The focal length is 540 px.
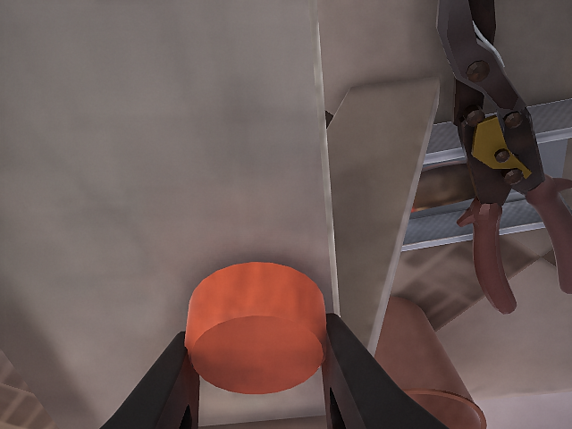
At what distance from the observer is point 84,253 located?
0.110m

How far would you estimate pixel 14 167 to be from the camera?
0.096 meters

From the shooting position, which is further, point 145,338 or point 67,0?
point 145,338

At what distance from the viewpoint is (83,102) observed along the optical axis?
88mm

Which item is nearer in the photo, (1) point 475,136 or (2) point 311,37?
(2) point 311,37

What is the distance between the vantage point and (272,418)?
15.2 centimetres

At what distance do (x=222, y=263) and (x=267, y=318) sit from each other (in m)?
0.020

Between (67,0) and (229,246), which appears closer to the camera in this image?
(67,0)

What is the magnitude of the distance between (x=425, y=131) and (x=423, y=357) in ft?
0.617

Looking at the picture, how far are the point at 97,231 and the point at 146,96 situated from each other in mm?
32

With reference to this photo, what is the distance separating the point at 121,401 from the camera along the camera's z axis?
0.144m

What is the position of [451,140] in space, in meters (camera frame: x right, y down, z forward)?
(0.101, -0.045, 0.331)

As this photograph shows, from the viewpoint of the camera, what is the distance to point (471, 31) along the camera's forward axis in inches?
10.46

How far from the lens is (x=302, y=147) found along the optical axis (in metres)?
0.095

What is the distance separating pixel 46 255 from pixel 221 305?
1.55 inches

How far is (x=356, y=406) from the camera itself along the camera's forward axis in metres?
0.077

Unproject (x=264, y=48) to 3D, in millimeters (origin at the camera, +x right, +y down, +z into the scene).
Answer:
(-3, -26, 84)
